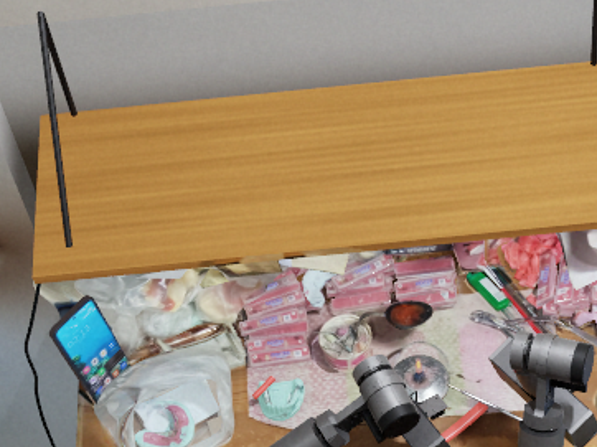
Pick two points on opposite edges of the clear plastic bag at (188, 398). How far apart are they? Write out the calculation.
True size ≈ 19.5 cm
Edge pixels: (113, 440), (230, 375)
Apparent size = √((230 − 113)² + (440 − 375)²) = 134 px
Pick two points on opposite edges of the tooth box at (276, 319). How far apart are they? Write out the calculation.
True size ≈ 9.0 cm
Edge pixels: (240, 328), (298, 315)
Apparent size = √((298 − 240)² + (328 − 315)²) = 59 px
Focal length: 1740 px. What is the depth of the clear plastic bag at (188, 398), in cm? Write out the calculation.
Depth = focal length × true size / apparent size = 1740 × 19.5 / 134 = 253.2 cm
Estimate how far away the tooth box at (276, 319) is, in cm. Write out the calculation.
Depth = focal length × true size / apparent size = 1740 × 9.0 / 59 = 265.4 cm
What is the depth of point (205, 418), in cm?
258.3
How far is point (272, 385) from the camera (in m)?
2.625
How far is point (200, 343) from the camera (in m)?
2.673
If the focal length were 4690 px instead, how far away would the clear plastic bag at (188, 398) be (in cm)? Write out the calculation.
Depth = focal length × true size / apparent size = 4690 × 19.5 / 134 = 682.5 cm
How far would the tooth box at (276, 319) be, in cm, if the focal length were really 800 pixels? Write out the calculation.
Depth = focal length × true size / apparent size = 800 × 9.0 / 59 = 122.0 cm
